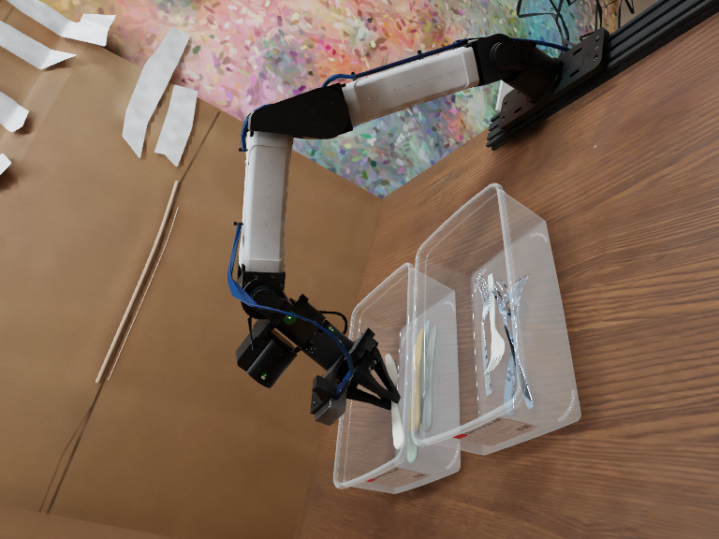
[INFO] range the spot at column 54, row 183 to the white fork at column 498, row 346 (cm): 82.2
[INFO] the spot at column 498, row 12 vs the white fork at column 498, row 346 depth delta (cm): 98.8
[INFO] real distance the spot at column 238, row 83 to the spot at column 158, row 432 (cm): 76.1
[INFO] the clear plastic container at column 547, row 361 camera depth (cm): 56.3
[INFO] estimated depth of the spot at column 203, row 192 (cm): 108.9
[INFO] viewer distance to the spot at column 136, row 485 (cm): 91.7
